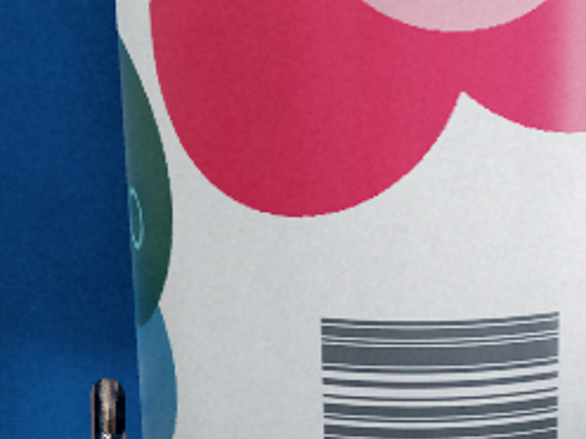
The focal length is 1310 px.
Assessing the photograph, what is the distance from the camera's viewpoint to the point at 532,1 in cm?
10.5

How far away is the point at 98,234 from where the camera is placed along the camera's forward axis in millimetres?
178

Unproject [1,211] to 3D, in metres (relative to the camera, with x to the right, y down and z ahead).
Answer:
(-0.038, -0.001, 0.178)

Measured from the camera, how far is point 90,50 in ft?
0.565

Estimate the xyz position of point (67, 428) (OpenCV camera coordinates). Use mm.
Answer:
(-30, 29, 185)

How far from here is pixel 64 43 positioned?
0.566 ft

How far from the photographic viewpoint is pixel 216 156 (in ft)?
0.380

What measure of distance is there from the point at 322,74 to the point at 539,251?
24 millimetres

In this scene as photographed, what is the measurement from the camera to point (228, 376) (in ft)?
0.395

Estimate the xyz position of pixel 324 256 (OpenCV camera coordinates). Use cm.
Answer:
(0.3, 0.3, 11.2)

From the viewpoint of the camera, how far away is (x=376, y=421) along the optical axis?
114 millimetres

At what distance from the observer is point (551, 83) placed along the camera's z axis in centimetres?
10.7

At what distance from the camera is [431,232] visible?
0.109 m
